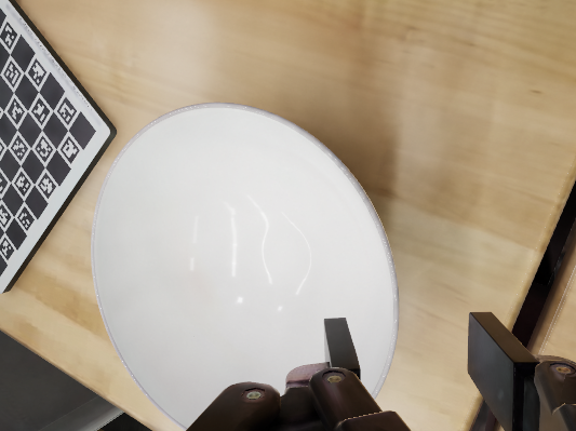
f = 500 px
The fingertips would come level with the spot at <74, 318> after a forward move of 23.5 centimeters.
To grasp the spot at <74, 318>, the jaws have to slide left.
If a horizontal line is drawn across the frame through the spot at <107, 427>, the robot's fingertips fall above it.
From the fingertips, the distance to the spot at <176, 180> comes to 16.9 centimeters.
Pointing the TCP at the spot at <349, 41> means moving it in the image up.
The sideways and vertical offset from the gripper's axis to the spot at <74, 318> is 21.8 centimeters left and 8.5 centimeters down.
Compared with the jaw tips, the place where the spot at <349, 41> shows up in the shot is higher.
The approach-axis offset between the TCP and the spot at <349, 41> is 13.1 centimeters.
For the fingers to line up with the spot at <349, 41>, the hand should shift 0.7 centimeters left.
